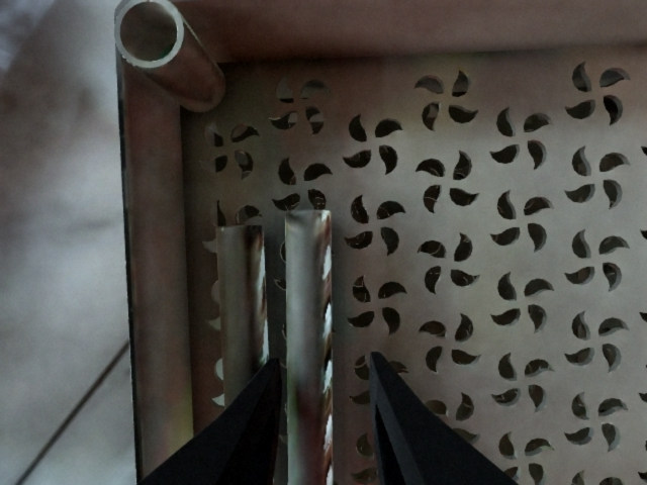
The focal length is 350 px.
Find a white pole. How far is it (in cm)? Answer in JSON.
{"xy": [312, 380], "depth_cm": 10.9}
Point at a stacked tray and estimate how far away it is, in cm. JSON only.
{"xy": [225, 58], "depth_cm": 11.8}
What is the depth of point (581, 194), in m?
0.154
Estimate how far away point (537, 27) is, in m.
0.105
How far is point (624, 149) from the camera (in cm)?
11.8
